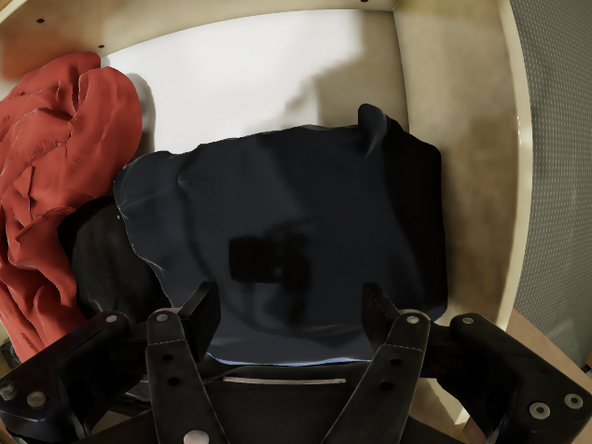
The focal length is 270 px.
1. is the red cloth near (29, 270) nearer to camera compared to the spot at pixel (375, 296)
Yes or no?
no
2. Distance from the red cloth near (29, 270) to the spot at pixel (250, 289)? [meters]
about 0.196 meters
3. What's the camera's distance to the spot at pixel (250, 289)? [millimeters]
about 180 millimeters
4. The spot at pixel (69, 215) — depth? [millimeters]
about 184 millimeters
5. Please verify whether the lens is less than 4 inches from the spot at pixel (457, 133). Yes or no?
no
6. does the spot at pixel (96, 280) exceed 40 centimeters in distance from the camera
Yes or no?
no
